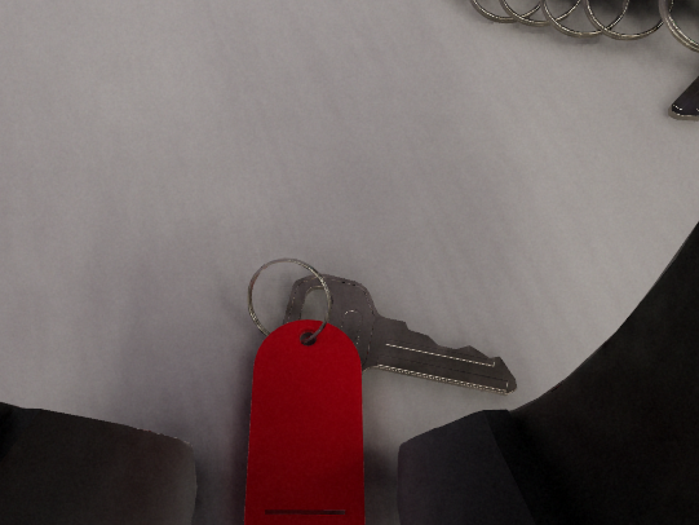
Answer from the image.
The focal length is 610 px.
- Can you tell how far the surface at (x=660, y=128) is from the camera? [mm] Format: JSON
- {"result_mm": 157}
- Can you see whether the surface at (x=575, y=107) or the red key tag at (x=291, y=472) is farther from the camera? Format: JSON
- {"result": "surface at (x=575, y=107)"}
- Looking at this photo, what's the depth of the surface at (x=45, y=515)? [mm] Format: JSON
- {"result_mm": 53}
- Along the viewing direction, how far away is the surface at (x=164, y=65)? [mm] Format: JSON
- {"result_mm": 162}
- Which is nearer to the camera, would you say: the surface at (x=601, y=39) or the surface at (x=443, y=220)? Format: JSON
- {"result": "surface at (x=443, y=220)"}
- Compute the depth of the surface at (x=448, y=137) in camera coordinates. [mm] Format: JSON
- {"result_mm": 154}
